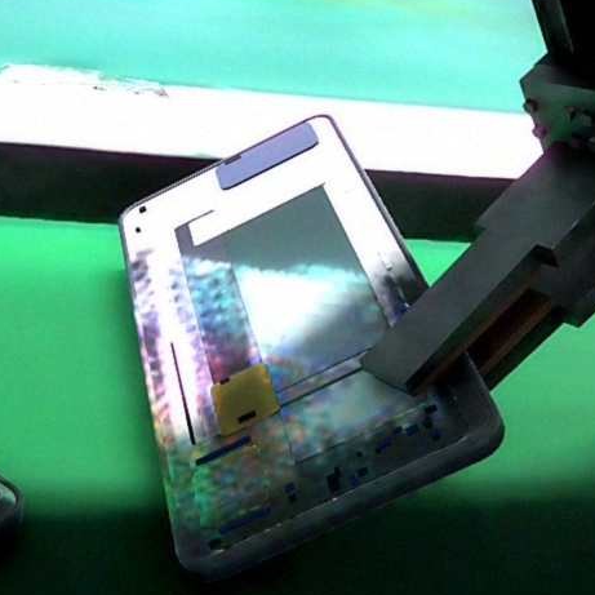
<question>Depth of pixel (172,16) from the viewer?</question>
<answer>57.1 centimetres</answer>
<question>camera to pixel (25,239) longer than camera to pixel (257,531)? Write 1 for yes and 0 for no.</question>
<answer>1</answer>
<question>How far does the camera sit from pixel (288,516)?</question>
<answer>25.9 centimetres</answer>
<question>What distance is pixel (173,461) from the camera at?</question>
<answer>28.9 centimetres</answer>
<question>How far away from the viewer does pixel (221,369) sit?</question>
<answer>30.8 centimetres</answer>
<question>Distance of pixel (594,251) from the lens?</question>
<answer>30.2 centimetres</answer>
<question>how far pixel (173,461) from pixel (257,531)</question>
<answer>3.8 centimetres</answer>
